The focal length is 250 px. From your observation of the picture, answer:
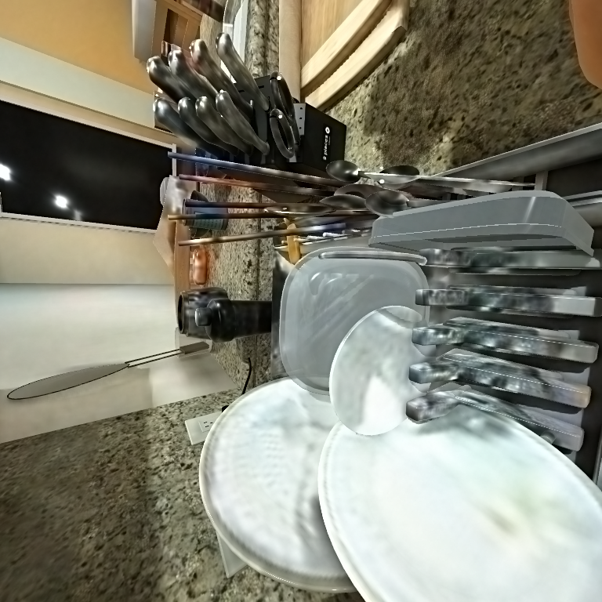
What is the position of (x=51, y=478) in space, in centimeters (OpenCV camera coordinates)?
(-36.7, 26.1, 36.0)

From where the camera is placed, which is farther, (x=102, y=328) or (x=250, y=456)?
(x=102, y=328)

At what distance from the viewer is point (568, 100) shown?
230 millimetres

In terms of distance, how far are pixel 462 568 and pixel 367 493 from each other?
2.64 inches

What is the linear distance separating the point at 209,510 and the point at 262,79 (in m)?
0.54

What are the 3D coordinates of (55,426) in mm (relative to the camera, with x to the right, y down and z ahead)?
(-495, 254, 494)

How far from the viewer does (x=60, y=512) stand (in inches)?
12.37

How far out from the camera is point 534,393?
0.718ft

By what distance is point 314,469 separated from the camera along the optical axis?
258 millimetres

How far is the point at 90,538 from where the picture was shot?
287 mm

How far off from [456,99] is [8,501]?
78.0cm

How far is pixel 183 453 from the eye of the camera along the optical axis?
0.42 meters

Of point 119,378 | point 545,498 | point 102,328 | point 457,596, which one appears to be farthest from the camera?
point 102,328

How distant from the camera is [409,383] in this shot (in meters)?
0.25

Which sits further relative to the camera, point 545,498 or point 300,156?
point 300,156

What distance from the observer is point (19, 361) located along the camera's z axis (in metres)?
0.77
